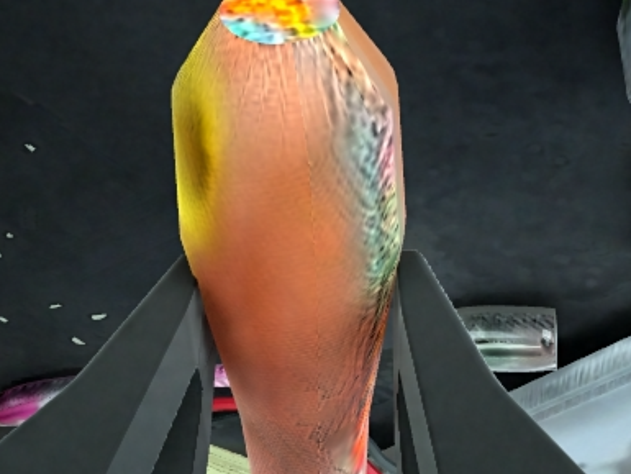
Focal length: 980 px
Let me know whether pixel <551, 445> is farther from the camera than 0.061 m.
(A) No (B) Yes
(B)
depth of pixel <13, 302>
(A) 0.296 m (B) 0.546 m (C) 1.006 m
(A)
What is the distance between the camera and pixel <102, 299>?
(A) 0.290 m (B) 0.137 m
(A)
